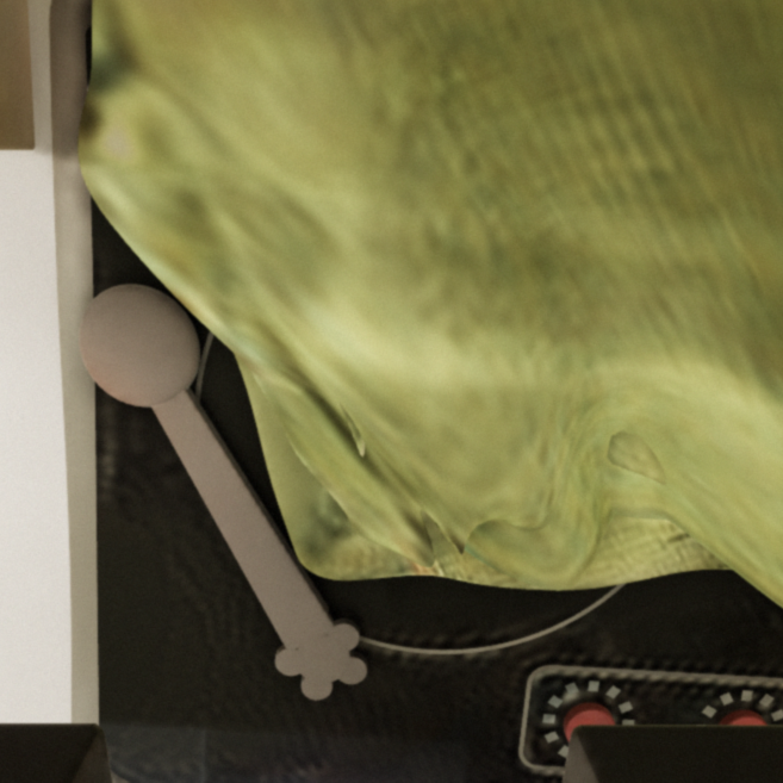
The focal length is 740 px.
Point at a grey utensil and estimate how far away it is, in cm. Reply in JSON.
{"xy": [118, 352], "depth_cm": 14.9}
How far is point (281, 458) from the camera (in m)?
0.155
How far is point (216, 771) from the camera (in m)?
0.180
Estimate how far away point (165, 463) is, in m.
0.162
